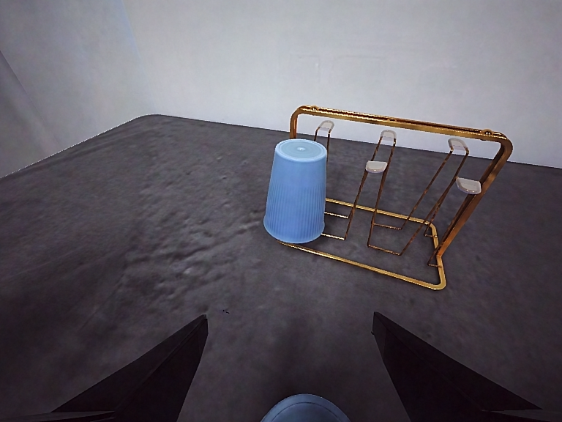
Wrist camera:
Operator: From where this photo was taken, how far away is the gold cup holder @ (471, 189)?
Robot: 21.5 centimeters
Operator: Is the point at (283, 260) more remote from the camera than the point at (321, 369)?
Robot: yes
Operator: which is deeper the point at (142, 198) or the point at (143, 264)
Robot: the point at (142, 198)
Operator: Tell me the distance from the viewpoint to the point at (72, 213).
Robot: 40.2 centimeters
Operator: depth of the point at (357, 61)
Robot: 52.1 centimeters
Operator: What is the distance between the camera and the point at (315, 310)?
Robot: 27.7 centimeters
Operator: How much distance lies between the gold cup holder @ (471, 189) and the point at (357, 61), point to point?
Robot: 43.4 centimeters
